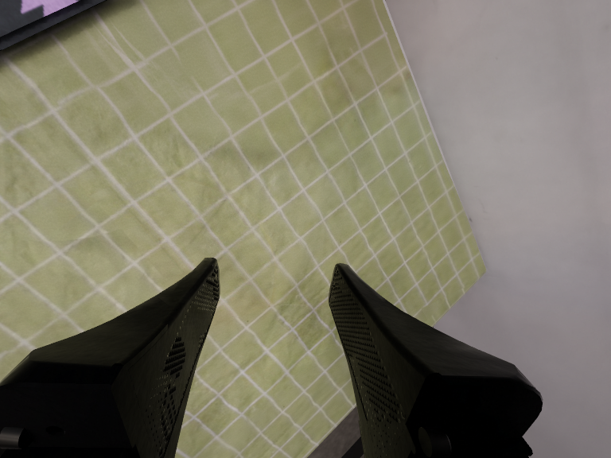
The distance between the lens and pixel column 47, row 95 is 0.188 metres.
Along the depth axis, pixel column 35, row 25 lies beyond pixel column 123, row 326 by 0.114 metres.
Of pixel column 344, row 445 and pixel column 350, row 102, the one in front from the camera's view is pixel column 350, row 102.
